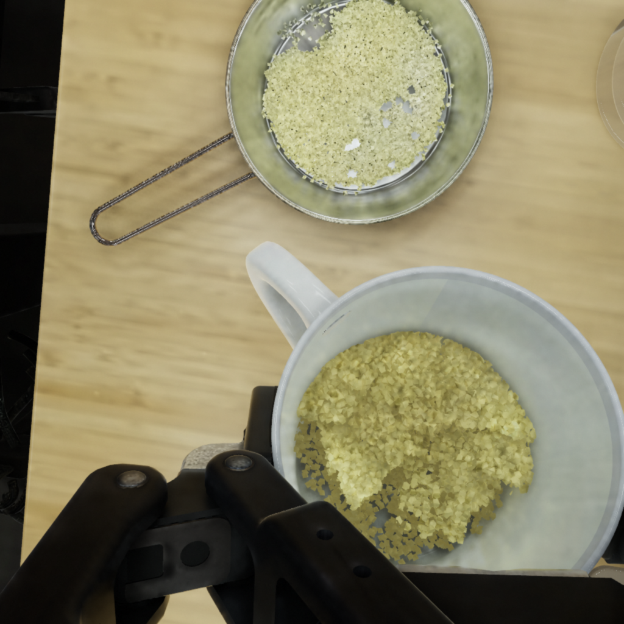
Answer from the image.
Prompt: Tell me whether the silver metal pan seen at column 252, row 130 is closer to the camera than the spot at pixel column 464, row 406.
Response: No.

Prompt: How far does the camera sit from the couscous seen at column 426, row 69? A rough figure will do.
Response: 12 in, roughly.

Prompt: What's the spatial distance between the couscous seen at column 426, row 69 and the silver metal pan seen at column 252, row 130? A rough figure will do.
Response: Just about 3 in.

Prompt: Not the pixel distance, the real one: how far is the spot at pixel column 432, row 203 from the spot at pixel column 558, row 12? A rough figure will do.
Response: roughly 4 in

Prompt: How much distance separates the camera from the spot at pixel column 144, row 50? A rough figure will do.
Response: 12 in or so.

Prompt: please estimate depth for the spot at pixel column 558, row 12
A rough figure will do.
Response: Roughly 12 in from the viewpoint.

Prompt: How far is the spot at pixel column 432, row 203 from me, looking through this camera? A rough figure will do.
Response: About 12 in from the camera.

